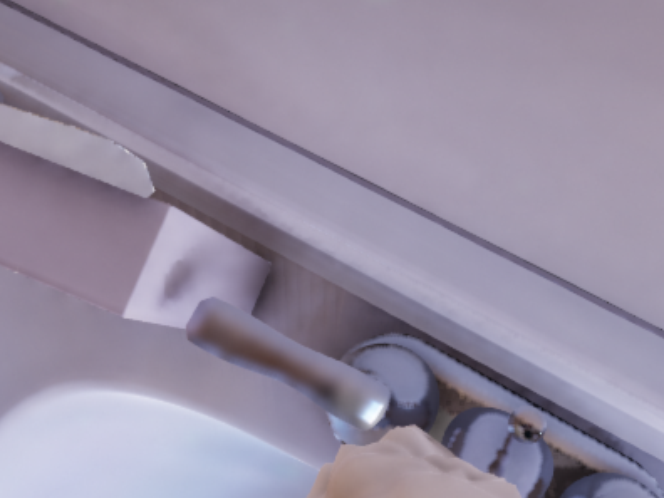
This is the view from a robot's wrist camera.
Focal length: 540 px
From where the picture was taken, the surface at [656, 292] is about 12.4 cm away.
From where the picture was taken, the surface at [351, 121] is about 14.3 cm away.
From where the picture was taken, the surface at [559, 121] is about 8.7 cm away.
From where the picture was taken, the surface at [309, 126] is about 16.6 cm away.
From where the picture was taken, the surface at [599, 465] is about 18.5 cm away.
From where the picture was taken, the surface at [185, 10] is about 14.2 cm away.
